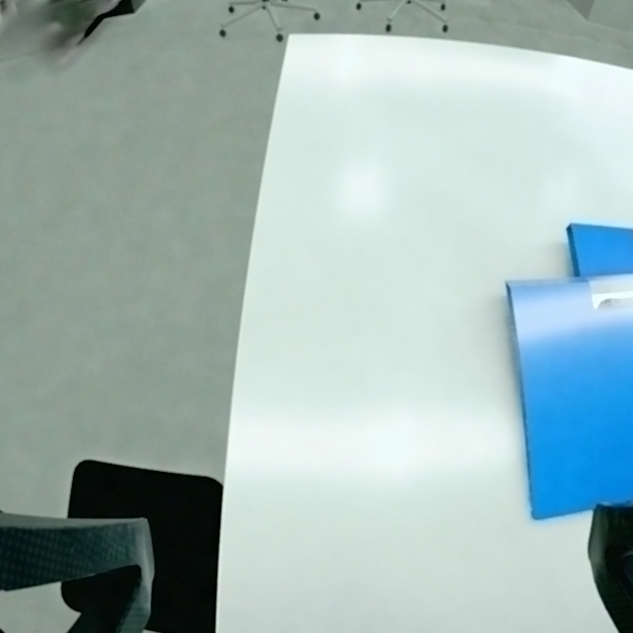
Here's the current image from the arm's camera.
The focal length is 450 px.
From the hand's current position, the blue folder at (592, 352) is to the right.
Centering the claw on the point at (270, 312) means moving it 7.1 centimetres to the left and 5.5 centimetres up.
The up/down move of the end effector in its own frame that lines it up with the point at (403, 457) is 7.2 centimetres down.
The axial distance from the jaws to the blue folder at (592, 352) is 30.0 centimetres.
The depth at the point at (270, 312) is 43.3 centimetres.
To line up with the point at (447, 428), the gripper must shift right.
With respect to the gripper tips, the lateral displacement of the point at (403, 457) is 5.1 centimetres to the right.
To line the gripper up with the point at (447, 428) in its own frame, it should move 9.2 centimetres to the right and 5.1 centimetres down.
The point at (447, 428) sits 36.6 centimetres from the camera.
